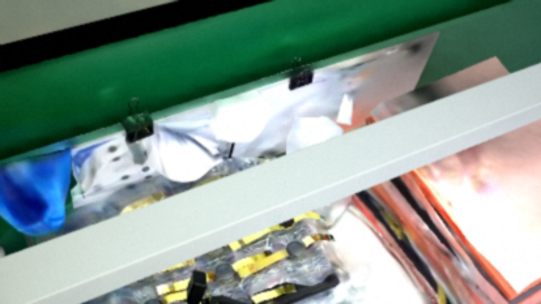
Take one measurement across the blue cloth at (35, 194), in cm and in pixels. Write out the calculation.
True span ≈ 15.2 cm
Edge pixels: (35, 155), (35, 238)
Apparent span = 238 - 155 = 83 px
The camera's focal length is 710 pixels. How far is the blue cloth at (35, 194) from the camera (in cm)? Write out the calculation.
Distance from the camera = focal length * true span / apparent span = 710 * 15.2 / 83 = 130.0 cm
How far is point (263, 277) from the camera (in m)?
1.464
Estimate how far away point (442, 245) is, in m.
1.426
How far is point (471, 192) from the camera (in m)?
1.417
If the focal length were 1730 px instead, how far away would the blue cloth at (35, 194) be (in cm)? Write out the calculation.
Distance from the camera = focal length * true span / apparent span = 1730 * 15.2 / 83 = 316.8 cm
